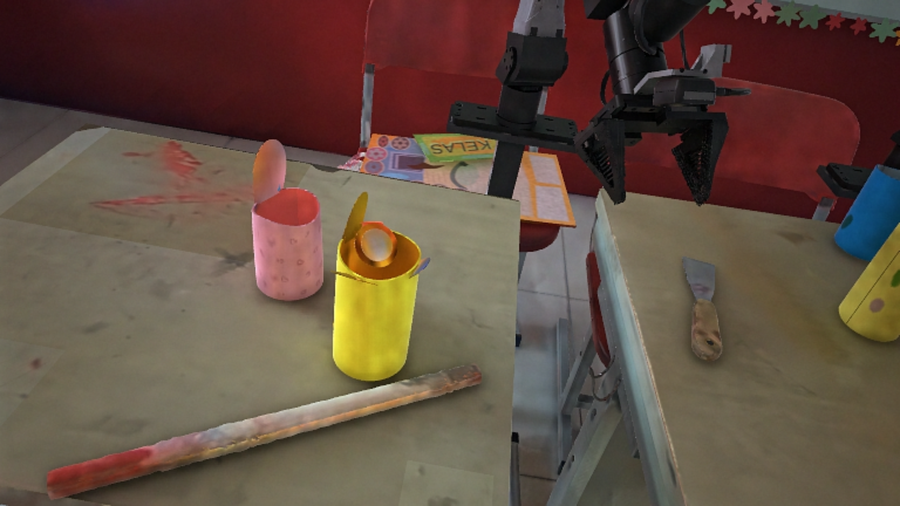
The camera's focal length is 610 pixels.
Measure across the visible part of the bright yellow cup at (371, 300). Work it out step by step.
Physical size: about 13.6 cm
Edges: (353, 378), (389, 229)
Size in the image = sqrt((389 - 353)^2 + (378 - 229)^2) = 153 px
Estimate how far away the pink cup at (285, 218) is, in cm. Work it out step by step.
Physical size: about 15.2 cm
Edges: (281, 144), (291, 300)
Size in the image = sqrt((291 - 281)^2 + (300 - 144)^2) = 156 px
Distance from the camera = focal length * physical size / size in the image = 610 * 15.2 / 156 = 59.4 cm
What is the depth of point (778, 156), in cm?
122.7
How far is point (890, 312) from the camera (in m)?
0.647
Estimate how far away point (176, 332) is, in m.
0.552
